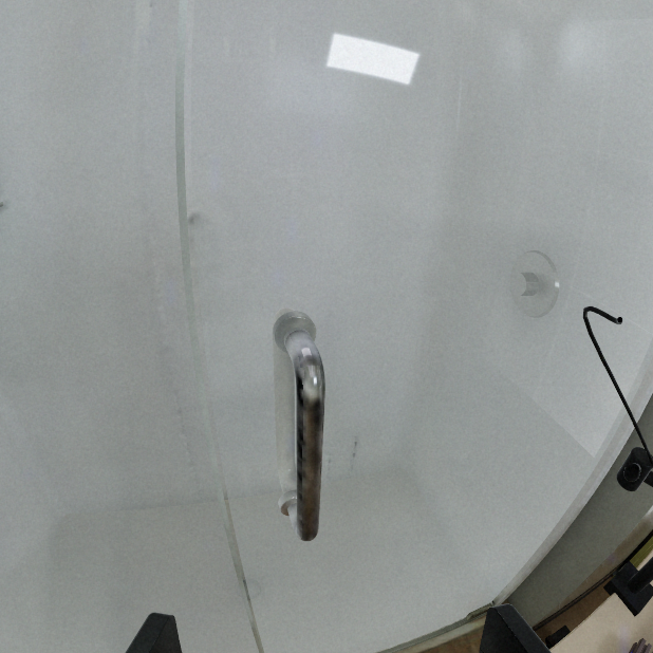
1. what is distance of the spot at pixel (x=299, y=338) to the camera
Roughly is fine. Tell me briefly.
Close to 28 cm.
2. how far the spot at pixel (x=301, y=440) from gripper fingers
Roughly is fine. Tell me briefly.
I estimate 19 cm.
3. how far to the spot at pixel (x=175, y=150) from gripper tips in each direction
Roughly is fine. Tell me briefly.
The fingertips need to go 9 cm to the left, 21 cm up and 10 cm forward.
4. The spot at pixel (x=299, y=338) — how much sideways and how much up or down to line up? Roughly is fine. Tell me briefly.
1 cm to the left and 10 cm up, then it's aligned.
